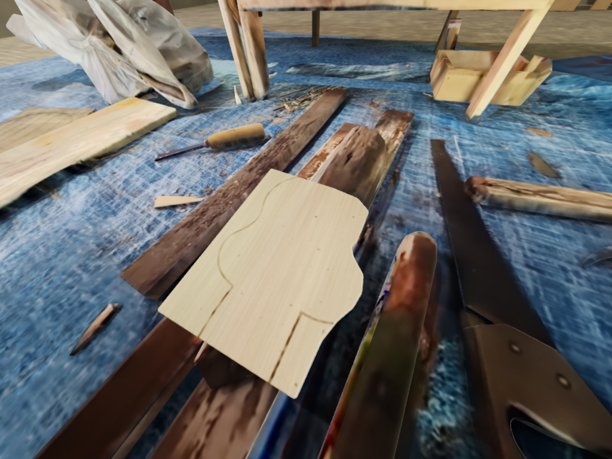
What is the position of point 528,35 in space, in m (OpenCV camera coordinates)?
(0.377, -0.328, 0.305)

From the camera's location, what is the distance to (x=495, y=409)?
5.26 inches

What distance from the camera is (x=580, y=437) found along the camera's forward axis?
125 mm

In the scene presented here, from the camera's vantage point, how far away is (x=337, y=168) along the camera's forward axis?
25.0 centimetres

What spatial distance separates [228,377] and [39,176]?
49.3cm

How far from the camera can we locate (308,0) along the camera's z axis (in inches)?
13.44

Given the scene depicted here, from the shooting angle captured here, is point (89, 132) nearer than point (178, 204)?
No

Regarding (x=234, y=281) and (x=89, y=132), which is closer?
(x=234, y=281)

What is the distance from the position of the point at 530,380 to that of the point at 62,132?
2.670 feet

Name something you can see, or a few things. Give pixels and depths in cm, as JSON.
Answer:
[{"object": "long dark plank", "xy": [193, 225], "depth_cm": 24.1}, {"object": "large pale plank", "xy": [87, 138], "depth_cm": 38.2}, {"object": "small wood chip", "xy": [86, 336], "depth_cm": 18.3}, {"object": "weathered wooden stick", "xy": [487, 190], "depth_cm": 25.4}]

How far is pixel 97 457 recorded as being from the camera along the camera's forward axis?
127 millimetres

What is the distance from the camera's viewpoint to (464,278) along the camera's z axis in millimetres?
199

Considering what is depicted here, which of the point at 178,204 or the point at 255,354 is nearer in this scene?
the point at 255,354

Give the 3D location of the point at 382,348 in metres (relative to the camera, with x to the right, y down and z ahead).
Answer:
(0.060, 0.093, 0.141)

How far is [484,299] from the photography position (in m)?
0.186

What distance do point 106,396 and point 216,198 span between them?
0.727 ft

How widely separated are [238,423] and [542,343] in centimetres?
25.8

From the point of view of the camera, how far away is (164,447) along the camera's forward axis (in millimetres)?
128
